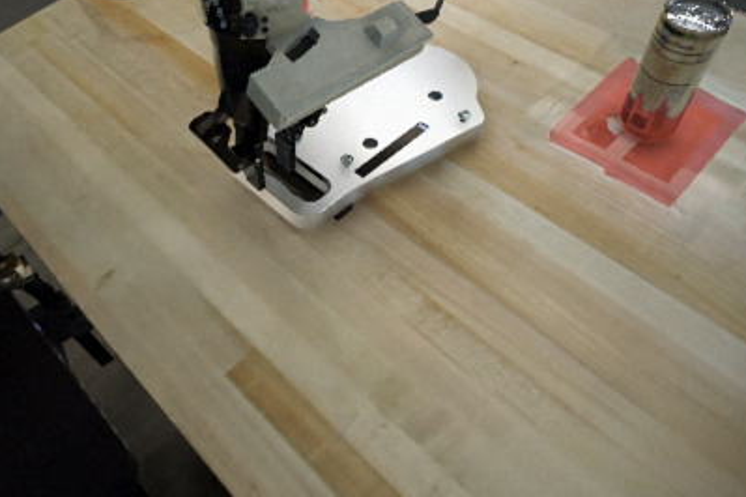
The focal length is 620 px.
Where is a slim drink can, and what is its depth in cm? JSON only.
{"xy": [659, 114], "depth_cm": 57.5}
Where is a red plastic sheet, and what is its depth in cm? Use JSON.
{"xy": [741, 116], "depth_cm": 61.6}
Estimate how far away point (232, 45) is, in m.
0.43
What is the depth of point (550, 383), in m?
0.48
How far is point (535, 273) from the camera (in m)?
0.54
